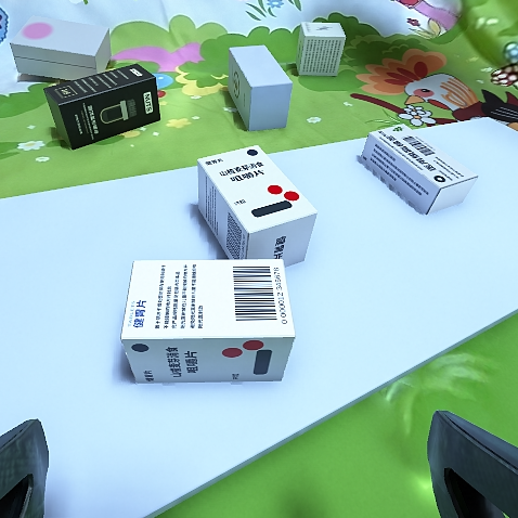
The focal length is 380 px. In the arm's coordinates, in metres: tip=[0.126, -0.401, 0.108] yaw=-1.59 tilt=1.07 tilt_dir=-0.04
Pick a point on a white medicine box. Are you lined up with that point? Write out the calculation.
White medicine box: at (232, 199)
Where the gripper would land, going straight down: (225, 500)
Error right in the picture ≈ 0.006 m
Error up in the picture ≈ 0.125 m
Picture right, in the arm's axes = (cos(yaw), sin(yaw)) = (cos(-1.59), sin(-1.59)) = (-0.019, -1.000)
Picture up, in the arm's axes = (-sin(yaw), cos(yaw)) = (1.000, -0.019)
Move = error right * picture right + error up * picture up = 0.006 * (-0.019, -1.000) + 0.125 * (1.000, -0.019) = (0.125, -0.008) m
New position = tip + move = (0.126, -0.401) + (0.125, -0.008) = (0.251, -0.409) m
Distance to move = sqrt(0.125^2 + (-0.008)^2) = 0.125 m
Lined up (within 0.02 m)? 0.125 >= 0.02, so no
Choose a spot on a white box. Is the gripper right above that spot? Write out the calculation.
White box: at (240, 313)
Where the gripper would land, going straight down: (225, 500)
Error right in the picture ≈ 0.006 m
Error up in the picture ≈ 0.054 m
Picture right, in the arm's axes = (cos(yaw), sin(yaw)) = (cos(-1.59), sin(-1.59)) = (-0.019, -1.000)
Picture up, in the arm's axes = (-sin(yaw), cos(yaw)) = (1.000, -0.019)
Move = error right * picture right + error up * picture up = 0.006 * (-0.019, -1.000) + 0.054 * (1.000, -0.019) = (0.054, -0.007) m
New position = tip + move = (0.126, -0.401) + (0.054, -0.007) = (0.180, -0.408) m
Distance to move = sqrt(0.054^2 + (-0.007)^2) = 0.054 m
Lined up (within 0.02 m)? 0.054 >= 0.02, so no
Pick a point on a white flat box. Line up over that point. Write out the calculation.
White flat box: at (85, 54)
Where the gripper would land, going straight down: (225, 500)
Error right in the picture ≈ -0.129 m
Error up in the picture ≈ 0.364 m
Picture right, in the arm's axes = (cos(yaw), sin(yaw)) = (cos(-1.59), sin(-1.59)) = (-0.019, -1.000)
Picture up, in the arm's axes = (-sin(yaw), cos(yaw)) = (1.000, -0.019)
Move = error right * picture right + error up * picture up = -0.129 * (-0.019, -1.000) + 0.364 * (1.000, -0.019) = (0.366, 0.122) m
New position = tip + move = (0.126, -0.401) + (0.366, 0.122) = (0.492, -0.279) m
Distance to move = sqrt(0.366^2 + 0.122^2) = 0.386 m
Lined up before the move (within 0.02 m)? 0.386 >= 0.02, so no
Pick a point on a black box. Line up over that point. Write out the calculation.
Black box: at (103, 107)
Where the gripper would land, going straight down: (225, 500)
Error right in the picture ≈ -0.093 m
Error up in the picture ≈ 0.266 m
Picture right, in the arm's axes = (cos(yaw), sin(yaw)) = (cos(-1.59), sin(-1.59)) = (-0.019, -1.000)
Picture up, in the arm's axes = (-sin(yaw), cos(yaw)) = (1.000, -0.019)
Move = error right * picture right + error up * picture up = -0.093 * (-0.019, -1.000) + 0.266 * (1.000, -0.019) = (0.268, 0.088) m
New position = tip + move = (0.126, -0.401) + (0.268, 0.088) = (0.394, -0.313) m
Distance to move = sqrt(0.268^2 + 0.088^2) = 0.282 m
Lined up before the move (within 0.02 m)? 0.282 >= 0.02, so no
